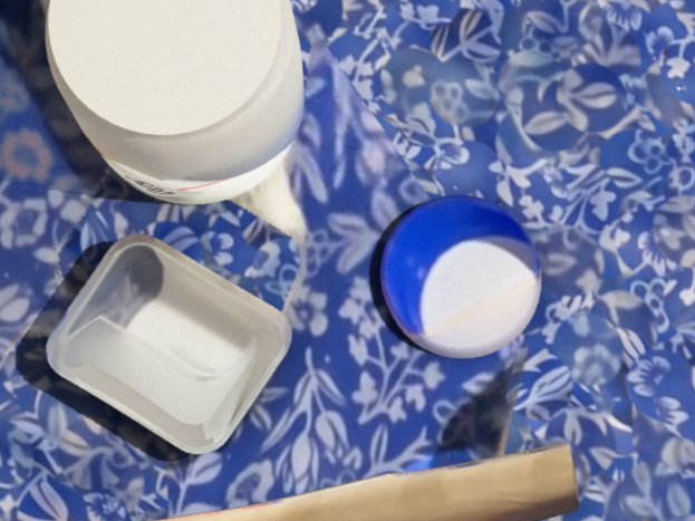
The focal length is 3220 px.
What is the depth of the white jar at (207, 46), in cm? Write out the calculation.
Actual span ≈ 10.1 cm
Edge pixels: (59, 89), (294, 22)
Apparent span = √((294 - 59)² + (89 - 22)²) = 244 px
Depth = focal length × actual span / apparent span = 3220 × 10.1 / 244 = 133.3 cm
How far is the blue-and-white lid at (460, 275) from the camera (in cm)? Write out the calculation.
Actual span ≈ 7.2 cm
Edge pixels: (460, 195), (460, 357)
Apparent span = 357 - 195 = 162 px
Depth = focal length × actual span / apparent span = 3220 × 7.2 / 162 = 143.1 cm
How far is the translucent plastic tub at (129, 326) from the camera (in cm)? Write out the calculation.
Actual span ≈ 9.0 cm
Edge pixels: (81, 288), (256, 396)
Apparent span = √((256 - 81)² + (396 - 288)²) = 206 px
Depth = focal length × actual span / apparent span = 3220 × 9.0 / 206 = 140.7 cm
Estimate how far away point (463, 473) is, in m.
1.38
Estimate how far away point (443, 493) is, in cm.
138.0
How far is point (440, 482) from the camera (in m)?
1.38
